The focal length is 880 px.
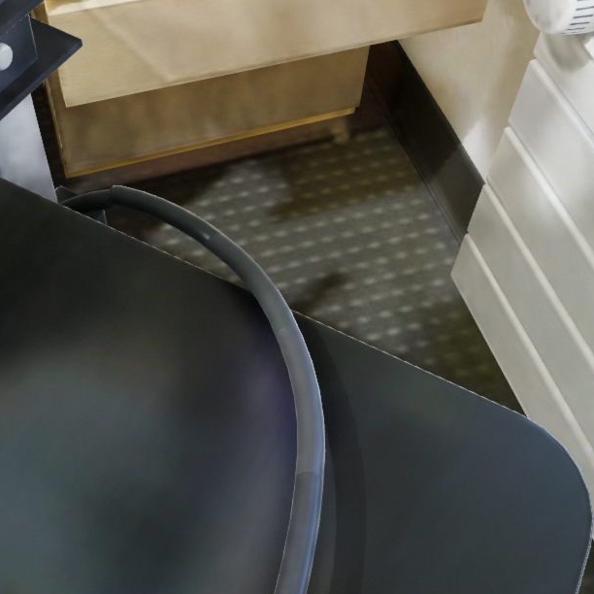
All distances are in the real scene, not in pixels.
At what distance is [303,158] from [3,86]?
1024mm

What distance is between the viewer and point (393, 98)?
124.1 centimetres

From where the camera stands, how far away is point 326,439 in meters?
0.183

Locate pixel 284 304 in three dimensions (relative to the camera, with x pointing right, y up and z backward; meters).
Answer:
(-0.003, -0.001, -0.190)

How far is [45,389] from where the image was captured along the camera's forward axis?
0.605 ft

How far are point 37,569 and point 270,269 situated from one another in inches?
37.29

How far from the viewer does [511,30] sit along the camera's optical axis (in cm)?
91.6

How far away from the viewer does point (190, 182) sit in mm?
1176

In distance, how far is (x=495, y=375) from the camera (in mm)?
1050

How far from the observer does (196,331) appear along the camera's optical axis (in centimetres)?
19.5

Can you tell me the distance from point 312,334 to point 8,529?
0.238 feet

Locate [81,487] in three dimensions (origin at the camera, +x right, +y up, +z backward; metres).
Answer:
(-0.042, -0.037, -0.174)

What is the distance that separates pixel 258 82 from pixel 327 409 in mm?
900

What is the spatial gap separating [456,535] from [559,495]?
0.023 m

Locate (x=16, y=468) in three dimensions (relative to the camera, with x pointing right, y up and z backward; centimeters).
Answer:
(-5.5, -3.3, -17.5)

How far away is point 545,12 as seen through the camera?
1.823 feet

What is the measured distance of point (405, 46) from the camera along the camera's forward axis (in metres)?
1.169

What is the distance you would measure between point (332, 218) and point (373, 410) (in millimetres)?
981
